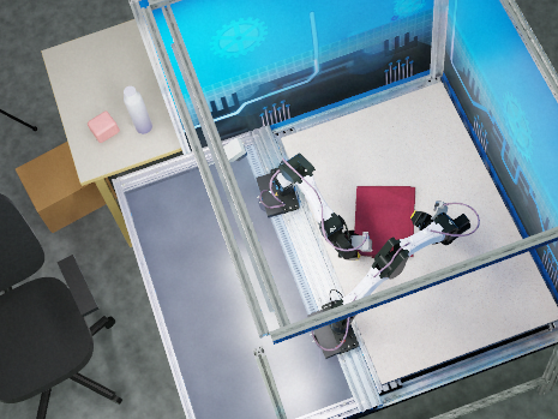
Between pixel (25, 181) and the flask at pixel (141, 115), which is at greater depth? pixel (25, 181)
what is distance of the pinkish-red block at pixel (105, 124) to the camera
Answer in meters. 4.32
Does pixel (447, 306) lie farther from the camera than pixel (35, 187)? Nope
